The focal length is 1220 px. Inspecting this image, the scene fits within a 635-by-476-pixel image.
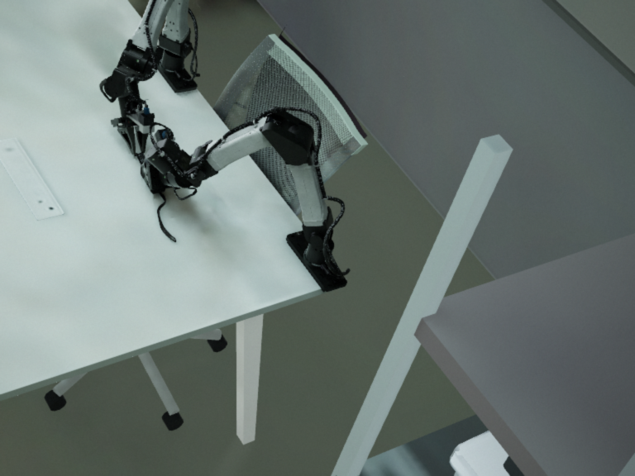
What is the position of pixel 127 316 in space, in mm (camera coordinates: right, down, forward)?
(-442, 184, 2834)

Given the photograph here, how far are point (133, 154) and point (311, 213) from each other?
0.553 m

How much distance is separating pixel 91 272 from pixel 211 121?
2.277 ft

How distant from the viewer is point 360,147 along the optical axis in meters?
3.151

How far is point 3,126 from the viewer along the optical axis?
10.447 ft

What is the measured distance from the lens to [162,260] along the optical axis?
9.801ft

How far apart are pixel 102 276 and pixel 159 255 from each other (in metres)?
0.162

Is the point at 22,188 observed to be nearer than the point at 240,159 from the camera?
Yes

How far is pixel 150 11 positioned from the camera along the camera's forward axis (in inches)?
122.83

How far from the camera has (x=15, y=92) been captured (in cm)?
329.2

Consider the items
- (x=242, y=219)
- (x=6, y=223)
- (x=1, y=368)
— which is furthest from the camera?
(x=242, y=219)

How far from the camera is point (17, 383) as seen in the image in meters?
2.627

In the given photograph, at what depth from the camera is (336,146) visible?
10.459 ft

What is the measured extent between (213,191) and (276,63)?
1.450 ft

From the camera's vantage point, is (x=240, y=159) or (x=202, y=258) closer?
(x=202, y=258)

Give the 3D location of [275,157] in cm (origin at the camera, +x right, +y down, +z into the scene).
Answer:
(-11.4, -22.1, 333.1)

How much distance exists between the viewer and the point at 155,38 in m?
3.164

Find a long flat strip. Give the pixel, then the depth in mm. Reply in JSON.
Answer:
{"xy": [31, 192], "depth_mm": 3039}
